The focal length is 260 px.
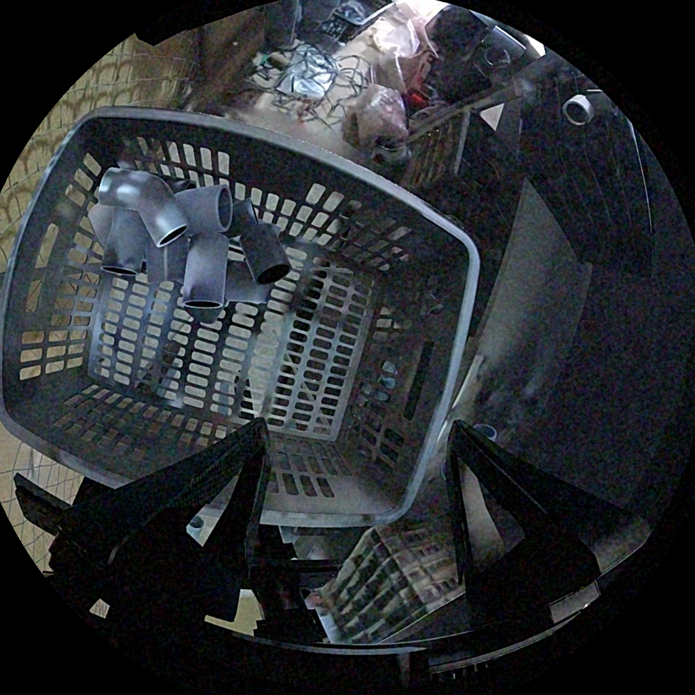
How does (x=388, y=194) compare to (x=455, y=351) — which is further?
(x=455, y=351)

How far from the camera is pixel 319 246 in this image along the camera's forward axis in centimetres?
33.4

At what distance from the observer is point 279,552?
0.310 meters

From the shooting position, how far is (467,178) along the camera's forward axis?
0.523m

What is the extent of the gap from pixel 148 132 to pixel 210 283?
166mm

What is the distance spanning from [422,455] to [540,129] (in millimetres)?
521

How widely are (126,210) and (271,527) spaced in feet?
1.555

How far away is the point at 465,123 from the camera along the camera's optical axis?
41.7 cm

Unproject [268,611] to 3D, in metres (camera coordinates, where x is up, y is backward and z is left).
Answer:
(-0.342, -0.203, 0.102)

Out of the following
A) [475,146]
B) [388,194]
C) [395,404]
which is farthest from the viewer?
[475,146]

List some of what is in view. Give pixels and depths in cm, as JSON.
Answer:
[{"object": "fitting", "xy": [146, 200], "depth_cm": 14.1}, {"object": "plastic bag", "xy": [372, 112], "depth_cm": 71.0}, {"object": "grey plastic basket", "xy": [326, 493], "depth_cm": 25.0}]

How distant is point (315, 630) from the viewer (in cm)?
17.2

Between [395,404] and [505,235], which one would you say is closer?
[395,404]

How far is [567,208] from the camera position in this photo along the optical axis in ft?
1.012

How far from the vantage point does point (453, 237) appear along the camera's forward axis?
22.9 cm

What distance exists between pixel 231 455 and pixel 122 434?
22.7 centimetres

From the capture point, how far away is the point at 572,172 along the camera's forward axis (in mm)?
223

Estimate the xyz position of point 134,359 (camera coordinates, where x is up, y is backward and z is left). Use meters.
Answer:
(-0.016, -0.265, 0.280)
